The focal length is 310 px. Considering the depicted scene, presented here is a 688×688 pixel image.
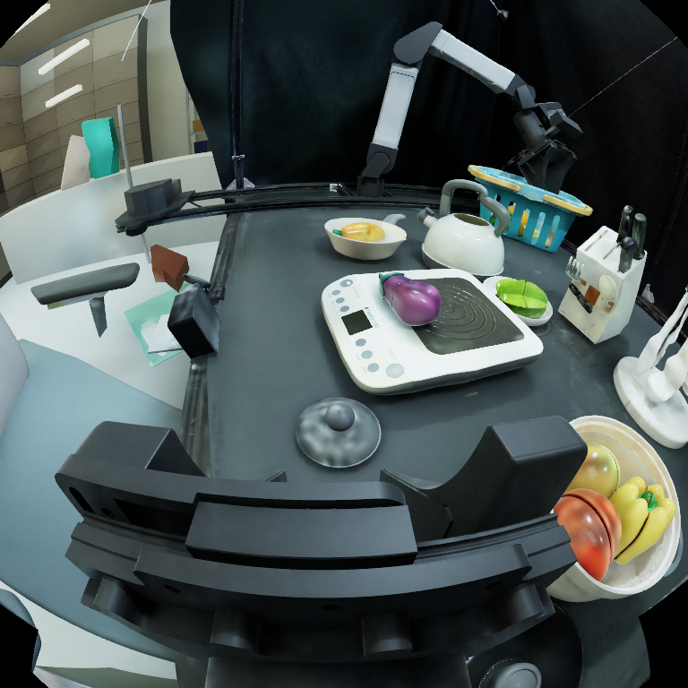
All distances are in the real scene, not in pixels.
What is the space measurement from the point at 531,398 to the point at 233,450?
9.80 inches

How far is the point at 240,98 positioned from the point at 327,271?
0.586 m

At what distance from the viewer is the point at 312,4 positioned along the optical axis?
431 millimetres

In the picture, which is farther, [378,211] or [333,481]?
[378,211]

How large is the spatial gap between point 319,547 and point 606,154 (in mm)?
816

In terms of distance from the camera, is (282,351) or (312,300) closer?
(282,351)

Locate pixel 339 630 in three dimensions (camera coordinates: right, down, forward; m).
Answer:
(-0.001, 0.040, 0.031)

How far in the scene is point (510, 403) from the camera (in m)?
0.237

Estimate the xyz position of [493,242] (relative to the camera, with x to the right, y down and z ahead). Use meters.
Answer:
(0.197, -0.135, 0.367)

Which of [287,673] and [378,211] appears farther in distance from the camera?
[378,211]

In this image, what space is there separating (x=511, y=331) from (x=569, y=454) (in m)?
0.247

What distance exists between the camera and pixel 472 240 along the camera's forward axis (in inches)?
14.37

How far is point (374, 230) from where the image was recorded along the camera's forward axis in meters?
0.437

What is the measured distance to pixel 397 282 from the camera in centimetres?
25.7

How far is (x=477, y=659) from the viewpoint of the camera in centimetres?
8.7

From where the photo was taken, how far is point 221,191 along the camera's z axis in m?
0.706

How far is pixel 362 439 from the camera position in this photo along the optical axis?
0.647ft

